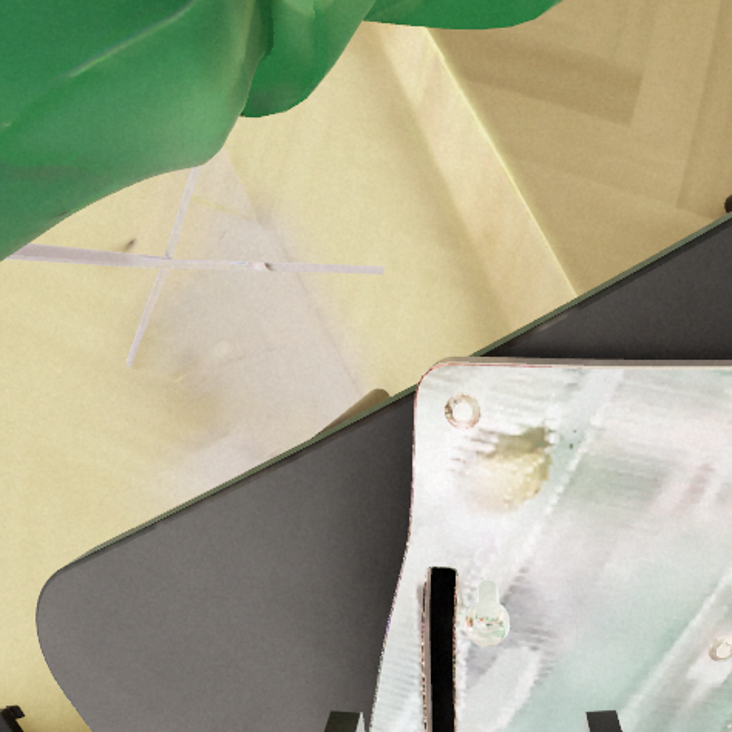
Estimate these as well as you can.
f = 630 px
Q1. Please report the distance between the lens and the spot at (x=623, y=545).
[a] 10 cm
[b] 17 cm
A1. [b]

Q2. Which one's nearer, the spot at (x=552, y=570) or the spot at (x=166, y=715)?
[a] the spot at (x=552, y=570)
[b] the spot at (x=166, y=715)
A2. [a]

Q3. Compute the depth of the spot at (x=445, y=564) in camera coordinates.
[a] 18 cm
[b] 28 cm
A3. [a]

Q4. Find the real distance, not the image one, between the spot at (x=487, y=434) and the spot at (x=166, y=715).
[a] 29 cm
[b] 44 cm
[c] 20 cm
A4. [c]

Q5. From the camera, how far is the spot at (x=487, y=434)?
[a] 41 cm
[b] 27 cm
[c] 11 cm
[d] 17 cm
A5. [d]

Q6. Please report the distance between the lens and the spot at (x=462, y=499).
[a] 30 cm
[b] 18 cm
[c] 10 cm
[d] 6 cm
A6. [b]

